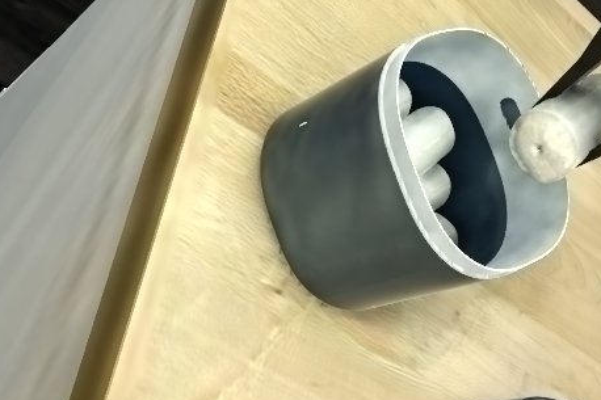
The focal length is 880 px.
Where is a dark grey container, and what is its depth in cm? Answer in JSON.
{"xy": [319, 182], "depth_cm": 46.3}
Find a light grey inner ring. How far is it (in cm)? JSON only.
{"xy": [480, 83], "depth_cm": 50.9}
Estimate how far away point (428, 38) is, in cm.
45.4
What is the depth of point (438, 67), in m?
0.508
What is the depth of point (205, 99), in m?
0.494
